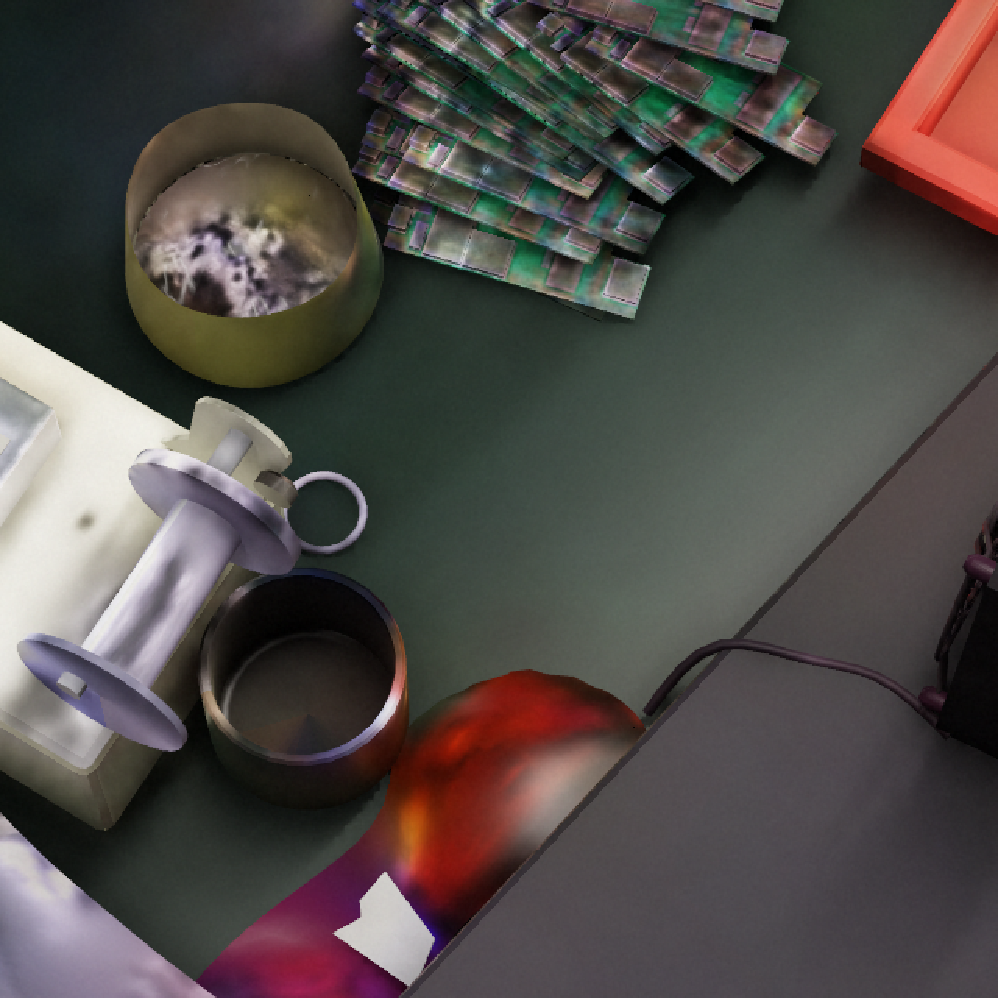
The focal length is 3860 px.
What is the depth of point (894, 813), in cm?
113.7
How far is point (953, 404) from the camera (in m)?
1.18
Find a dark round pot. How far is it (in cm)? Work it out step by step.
Location: (329, 714)
Edges: (204, 711), (406, 666)
Size in the image = √((406 - 204)² + (711 - 666)²) = 207 px
Physical size ≈ 6.1 cm
Depth = focal length × physical size / size in the image = 3860 × 6.1 / 207 = 113.7 cm
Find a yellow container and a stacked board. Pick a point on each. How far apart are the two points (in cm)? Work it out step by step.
Yellow container: pixel (336, 315), depth ≈ 119.9 cm
Stacked board: pixel (426, 60), depth ≈ 124.0 cm
Gap across the image ≈ 9.0 cm
Depth gap = 124.0 - 119.9 = 4.1 cm
Total distance = √(gap across the image² + depth gap²) = √(9.0² + 4.1²) = 9.9 cm
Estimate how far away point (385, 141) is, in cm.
123.9
